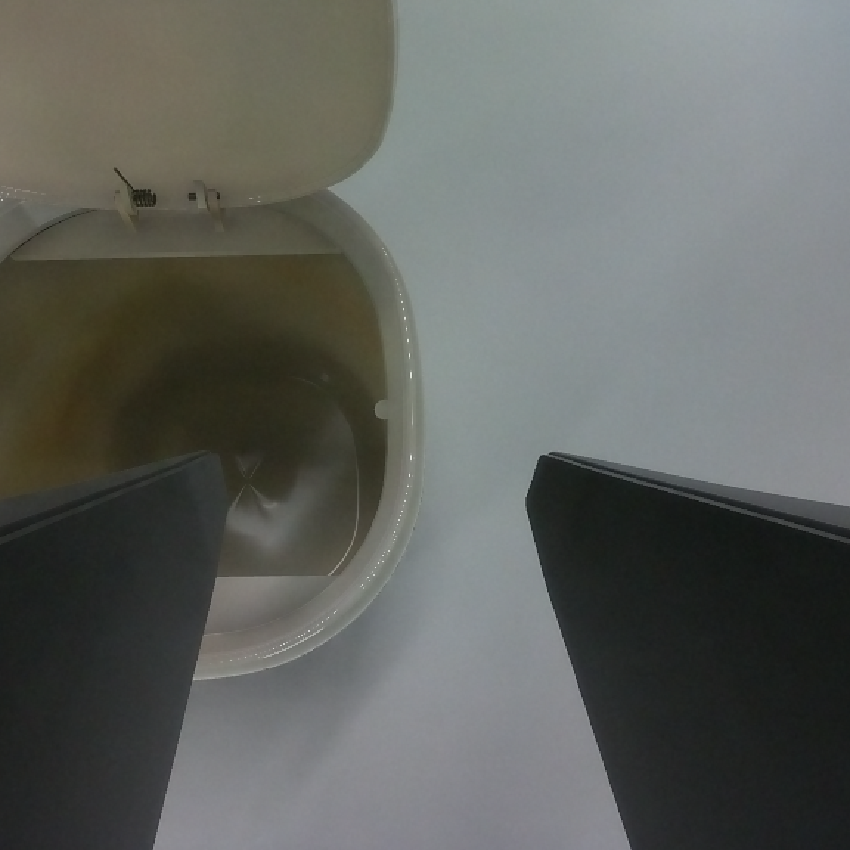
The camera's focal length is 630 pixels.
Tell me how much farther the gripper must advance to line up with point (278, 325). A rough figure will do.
16 cm
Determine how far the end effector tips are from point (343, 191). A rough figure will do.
26 cm
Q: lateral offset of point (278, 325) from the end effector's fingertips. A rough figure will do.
left: 3 cm
